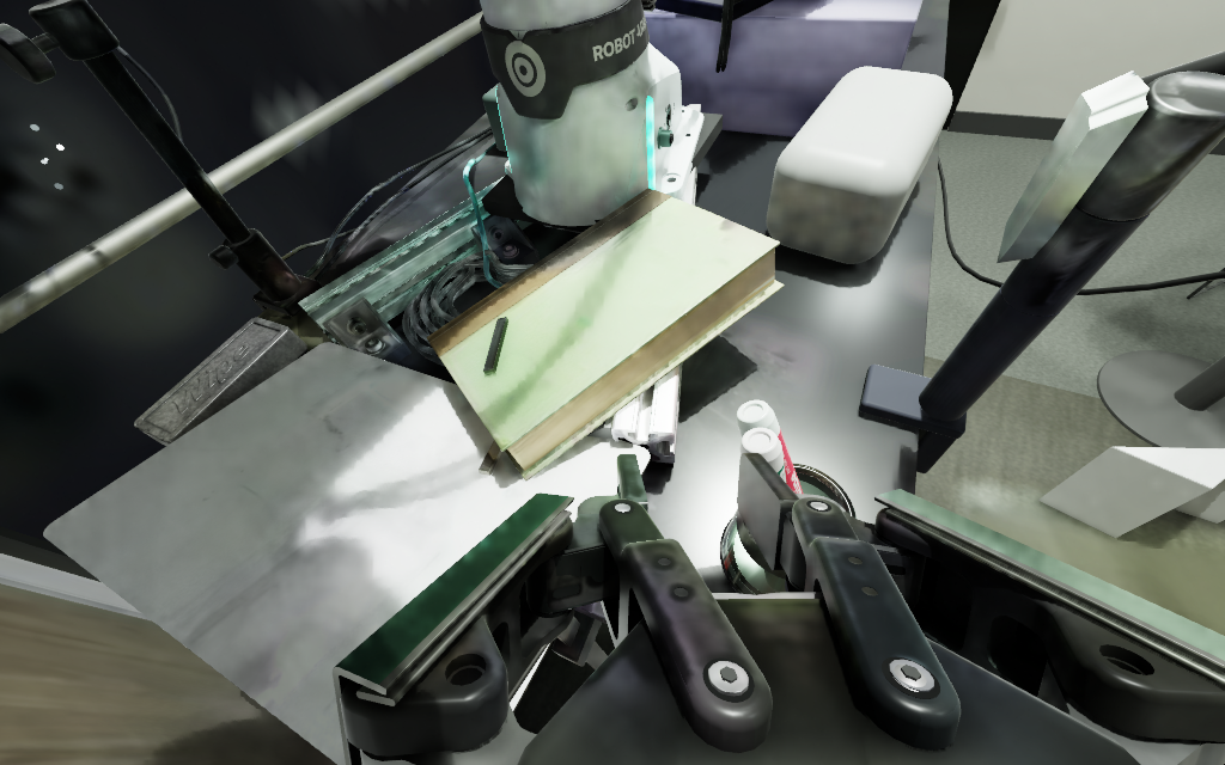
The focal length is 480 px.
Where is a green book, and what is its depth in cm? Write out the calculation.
Pixel: (552, 354)
Endpoints: (475, 410), (741, 225)
Size in the image = sqrt((741 - 475)^2 + (410 - 225)^2) = 324 px
Real size: about 21.5 cm
Distance from the camera = focal length * real size / size in the image = 480 * 21.5 / 324 = 31.9 cm
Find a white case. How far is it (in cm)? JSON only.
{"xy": [846, 141], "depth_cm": 37.5}
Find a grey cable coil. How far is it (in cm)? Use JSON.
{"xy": [434, 287], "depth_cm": 42.4}
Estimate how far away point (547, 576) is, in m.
0.11
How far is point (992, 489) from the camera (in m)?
1.23
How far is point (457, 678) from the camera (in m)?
0.07
